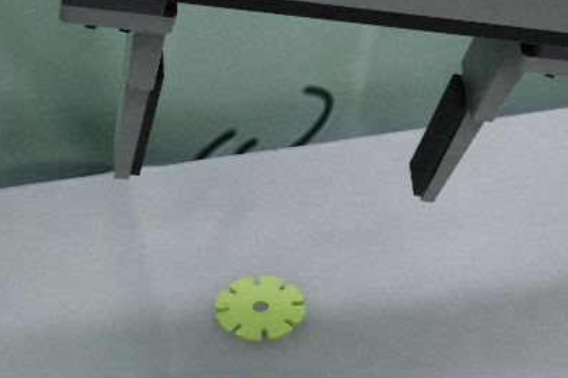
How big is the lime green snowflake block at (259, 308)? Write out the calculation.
Actual span ≈ 3.2 cm
Endpoints: (215, 308), (305, 308)
Span in the image = 305 - 215 = 90 px
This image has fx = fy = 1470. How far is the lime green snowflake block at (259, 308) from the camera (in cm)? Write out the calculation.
Depth = focal length * actual span / span in the image = 1470 * 3.2 / 90 = 52.3 cm
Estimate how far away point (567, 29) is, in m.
0.37
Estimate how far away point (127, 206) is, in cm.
57.1
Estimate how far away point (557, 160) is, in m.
0.61
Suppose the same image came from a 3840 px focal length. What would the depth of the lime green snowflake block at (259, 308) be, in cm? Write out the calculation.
Depth = focal length * actual span / span in the image = 3840 * 3.2 / 90 = 136.5 cm
